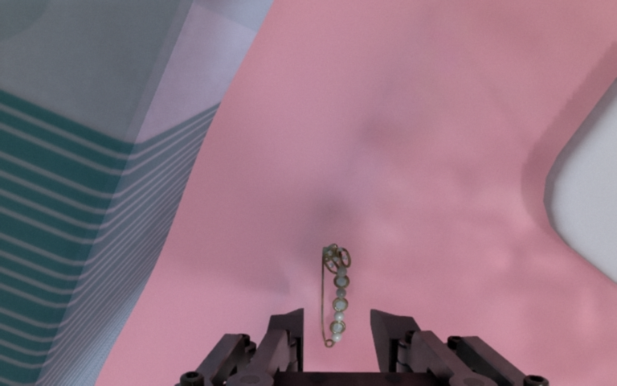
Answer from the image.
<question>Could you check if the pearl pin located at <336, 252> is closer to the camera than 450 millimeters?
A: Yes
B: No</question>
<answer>A</answer>
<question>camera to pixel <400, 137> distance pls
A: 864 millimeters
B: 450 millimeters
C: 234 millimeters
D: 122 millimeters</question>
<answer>C</answer>
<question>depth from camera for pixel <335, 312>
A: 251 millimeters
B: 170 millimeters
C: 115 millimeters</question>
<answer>A</answer>
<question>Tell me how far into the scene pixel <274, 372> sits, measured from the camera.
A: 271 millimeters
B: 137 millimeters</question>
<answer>B</answer>
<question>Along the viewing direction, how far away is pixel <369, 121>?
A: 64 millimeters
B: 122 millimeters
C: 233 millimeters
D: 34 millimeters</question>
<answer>C</answer>
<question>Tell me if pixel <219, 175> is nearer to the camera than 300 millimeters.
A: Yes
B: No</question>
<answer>A</answer>
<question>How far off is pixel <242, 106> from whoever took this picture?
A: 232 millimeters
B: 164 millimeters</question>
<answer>A</answer>
